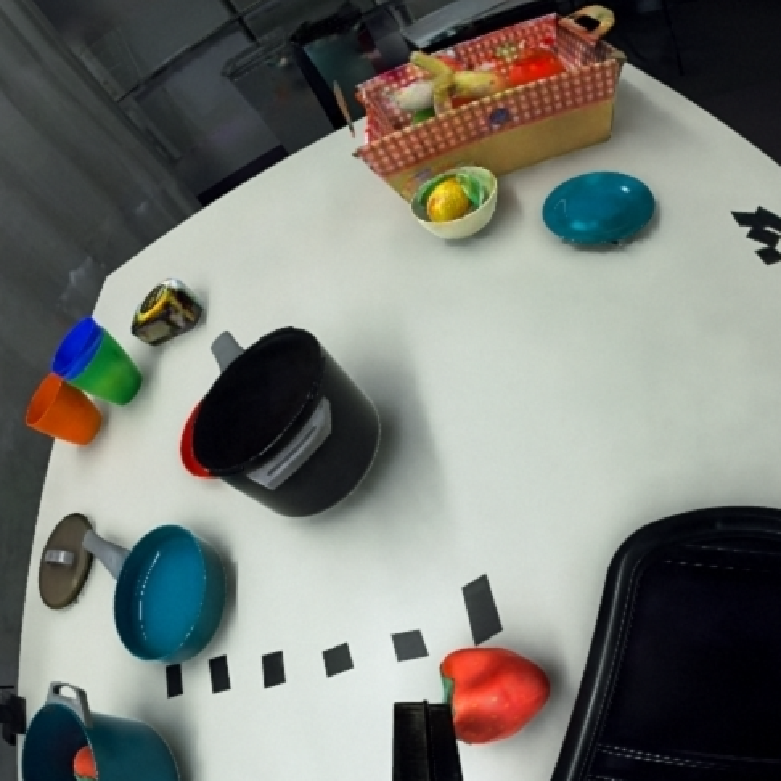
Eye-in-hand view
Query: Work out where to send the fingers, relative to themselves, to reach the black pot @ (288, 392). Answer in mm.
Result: Left by 86 millimeters, then up by 45 millimeters, then forward by 306 millimeters.
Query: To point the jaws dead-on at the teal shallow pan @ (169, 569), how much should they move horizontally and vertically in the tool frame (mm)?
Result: Left by 192 millimeters, then down by 102 millimeters.
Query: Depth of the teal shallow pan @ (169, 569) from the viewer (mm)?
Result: 385 millimeters.
